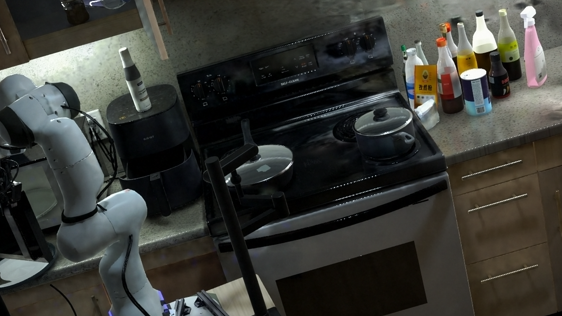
Operator: Say the depth of the saucepan lid at x=383, y=118. I need it in m. No need to be exact. Number only.
Robot: 2.7
Operator: Tell me which of the bottle at x=71, y=4 and the point at x=39, y=130 sits nearer to the lens.
Robot: point at x=39, y=130
Operator: Compared to the point at x=22, y=124, how much farther from the lens is the point at x=23, y=256? I need it in m. No need to be exact. Number only.
Robot: 0.6
Operator: Find the real distance, not the image one, between the saucepan lid at x=383, y=118 and the point at x=254, y=67. I need it in m. No need to be exact. Number only.
Robot: 0.6
Operator: Looking at this photo, what's the depth of the point at x=346, y=118? I need it in m. No need to be exact. Number only.
Robot: 3.1
Operator: What's the distance to the drawer at x=490, y=221 from the camera position? I need it in m. No need to be exact. Number only.
Robot: 2.9
